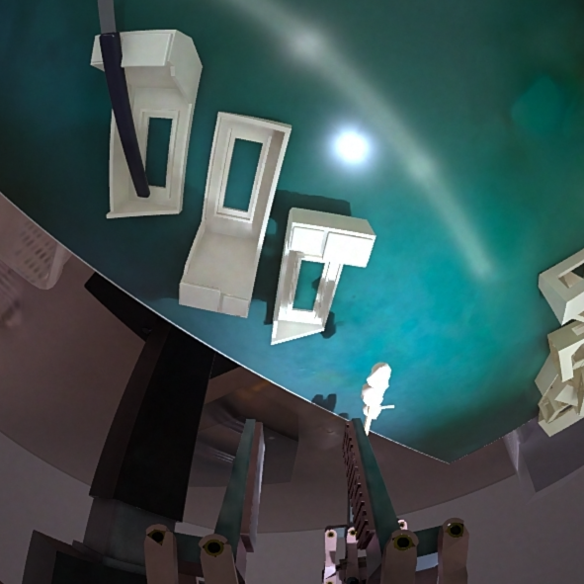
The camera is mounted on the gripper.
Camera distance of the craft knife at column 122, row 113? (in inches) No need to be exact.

Around 5 in.

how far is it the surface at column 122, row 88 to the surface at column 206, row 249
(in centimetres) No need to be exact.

I get 12 cm.

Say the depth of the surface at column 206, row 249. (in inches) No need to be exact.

Close to 8 in.

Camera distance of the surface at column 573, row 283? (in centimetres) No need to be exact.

23 cm, roughly.

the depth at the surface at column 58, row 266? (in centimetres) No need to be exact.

I'd say 37 cm.

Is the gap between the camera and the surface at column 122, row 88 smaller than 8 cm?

nope

